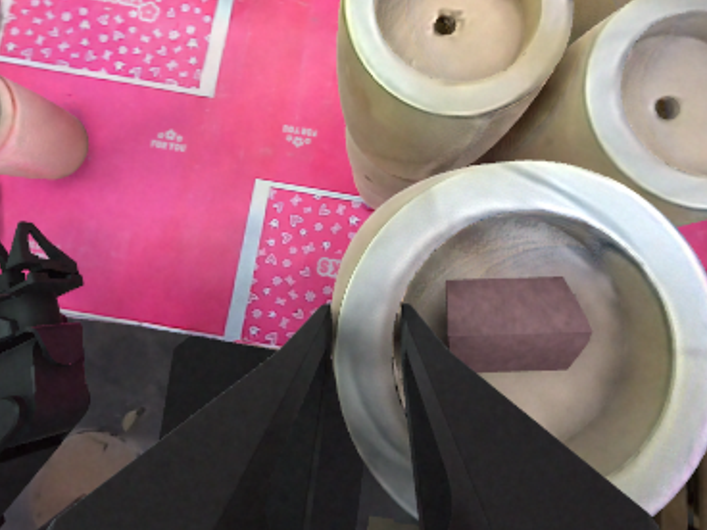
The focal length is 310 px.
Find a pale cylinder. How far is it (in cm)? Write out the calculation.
Position in the image: (20, 144)
Edges: (3, 174), (32, 92)
Size in the image = √((32 - 3)² + (174 - 92)²) = 87 px
Actual size ≈ 13.0 cm
Depth = focal length · actual size / size in the image = 310 · 13.0 / 87 = 46.3 cm
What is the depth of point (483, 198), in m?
0.10
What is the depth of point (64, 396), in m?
0.36
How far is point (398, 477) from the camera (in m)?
0.09
